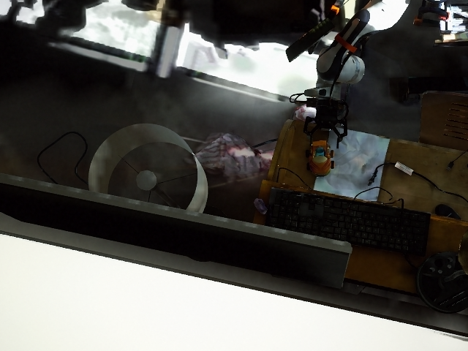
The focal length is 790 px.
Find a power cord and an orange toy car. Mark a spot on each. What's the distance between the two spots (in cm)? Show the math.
Power cord: pixel (403, 168), depth ~ 269.4 cm
Orange toy car: pixel (321, 168), depth ~ 269.4 cm
Offset in the image plane ~ 28.0 cm
Depth offset = 269.4 - 269.4 = 0.0 cm
Total distance = sqrt(offset in the image plane**2 + depth offset**2) = sqrt(28.0**2 + 0.0**2) = 28.0 cm
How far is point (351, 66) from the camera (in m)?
2.589
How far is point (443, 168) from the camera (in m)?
2.704
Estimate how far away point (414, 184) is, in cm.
270.4
